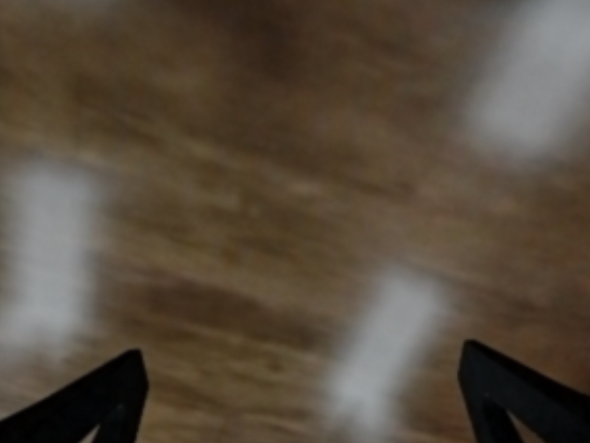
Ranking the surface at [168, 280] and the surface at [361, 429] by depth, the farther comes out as the surface at [361, 429].
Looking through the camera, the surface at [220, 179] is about 42.3 centimeters away.
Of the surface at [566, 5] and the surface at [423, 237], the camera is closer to the surface at [566, 5].
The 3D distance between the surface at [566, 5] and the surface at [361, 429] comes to 57.1 centimeters.
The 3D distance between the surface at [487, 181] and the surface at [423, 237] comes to 8.6 centimeters.
